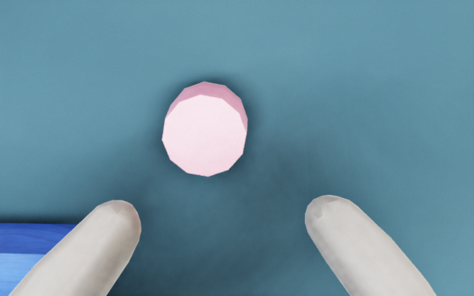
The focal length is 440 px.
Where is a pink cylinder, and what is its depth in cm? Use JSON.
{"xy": [189, 135], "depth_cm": 12.9}
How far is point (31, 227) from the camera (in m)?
0.156
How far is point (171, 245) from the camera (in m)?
0.163
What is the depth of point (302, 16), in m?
0.142
